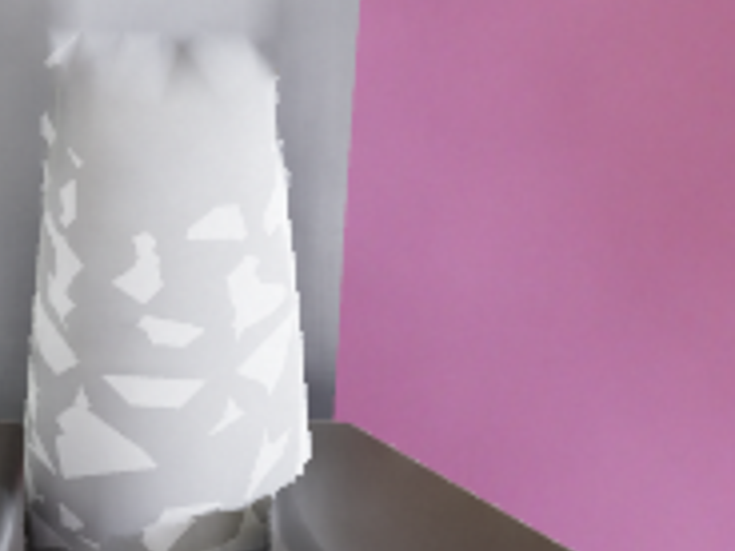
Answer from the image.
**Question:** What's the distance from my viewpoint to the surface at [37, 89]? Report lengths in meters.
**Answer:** 0.066 m

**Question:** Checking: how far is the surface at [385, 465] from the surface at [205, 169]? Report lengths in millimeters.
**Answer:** 12 mm

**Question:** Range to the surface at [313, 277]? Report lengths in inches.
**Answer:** 2.7 in

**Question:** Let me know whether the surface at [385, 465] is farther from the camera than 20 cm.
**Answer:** no

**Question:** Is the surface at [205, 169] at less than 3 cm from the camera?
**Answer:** no

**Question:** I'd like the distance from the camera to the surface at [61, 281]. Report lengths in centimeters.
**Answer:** 6.0 cm

